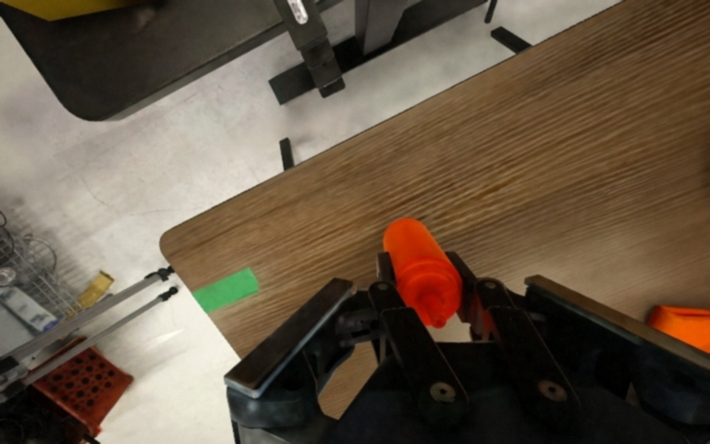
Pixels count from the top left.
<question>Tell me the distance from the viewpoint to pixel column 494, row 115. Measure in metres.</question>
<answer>Approx. 0.221 metres</answer>
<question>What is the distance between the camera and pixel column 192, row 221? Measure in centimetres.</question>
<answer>Approx. 24.6 centimetres</answer>
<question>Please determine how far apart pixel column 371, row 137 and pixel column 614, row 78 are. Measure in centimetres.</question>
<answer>Approx. 17.8 centimetres</answer>
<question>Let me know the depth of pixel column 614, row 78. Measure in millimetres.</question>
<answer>Approx. 214 millimetres</answer>
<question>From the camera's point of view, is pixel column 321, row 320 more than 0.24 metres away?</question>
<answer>No</answer>
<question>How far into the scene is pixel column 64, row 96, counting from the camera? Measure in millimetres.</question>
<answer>Approx. 187 millimetres</answer>
